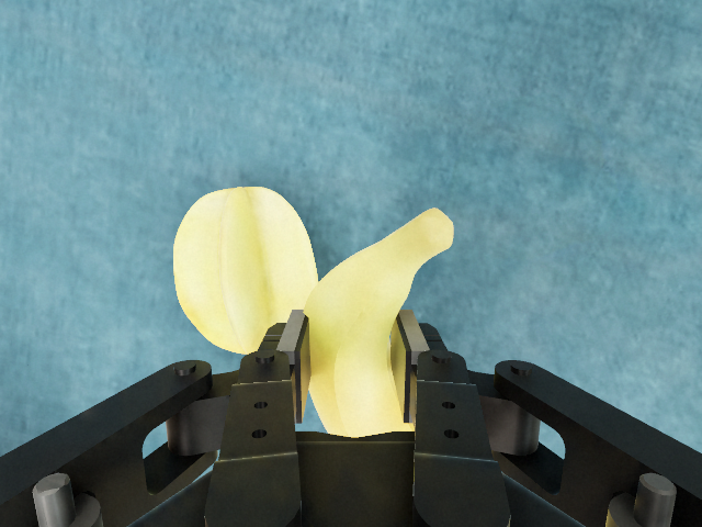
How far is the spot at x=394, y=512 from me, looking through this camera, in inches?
Roughly 2.6 inches
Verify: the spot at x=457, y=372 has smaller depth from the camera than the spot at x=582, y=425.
Nope
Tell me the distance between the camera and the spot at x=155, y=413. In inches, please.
Roughly 3.6 inches
